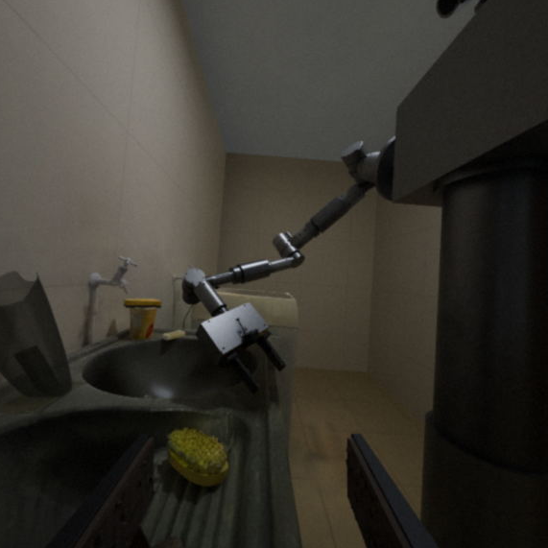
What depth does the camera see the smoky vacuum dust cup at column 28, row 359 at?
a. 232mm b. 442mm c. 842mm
b

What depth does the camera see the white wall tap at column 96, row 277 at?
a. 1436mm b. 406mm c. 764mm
c

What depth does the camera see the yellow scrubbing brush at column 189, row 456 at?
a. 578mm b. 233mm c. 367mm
c

